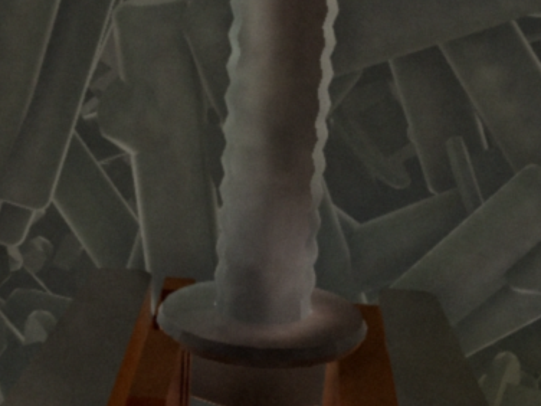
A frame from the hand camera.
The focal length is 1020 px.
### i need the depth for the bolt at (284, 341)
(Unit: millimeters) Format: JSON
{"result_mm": 58}

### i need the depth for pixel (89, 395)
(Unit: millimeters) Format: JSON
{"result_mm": 53}

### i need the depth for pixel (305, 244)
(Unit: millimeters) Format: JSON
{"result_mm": 60}

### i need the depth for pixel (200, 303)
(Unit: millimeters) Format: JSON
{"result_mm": 63}

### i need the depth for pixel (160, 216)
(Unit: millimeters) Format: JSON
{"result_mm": 68}

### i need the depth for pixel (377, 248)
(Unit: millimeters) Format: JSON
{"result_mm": 78}

